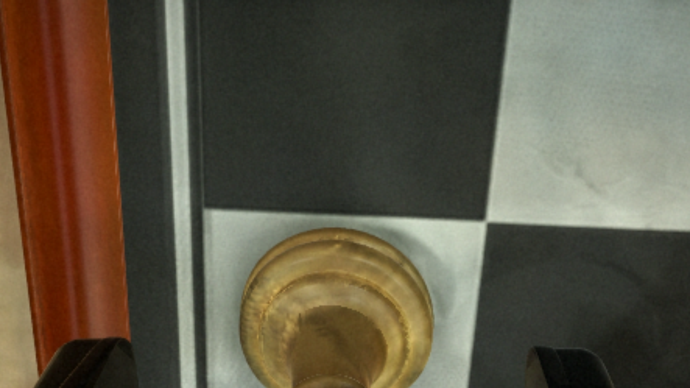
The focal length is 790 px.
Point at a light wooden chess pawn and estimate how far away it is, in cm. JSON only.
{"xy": [335, 365], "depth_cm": 9.7}
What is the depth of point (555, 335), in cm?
12.2
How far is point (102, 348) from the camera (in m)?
0.07
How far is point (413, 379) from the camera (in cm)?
11.5
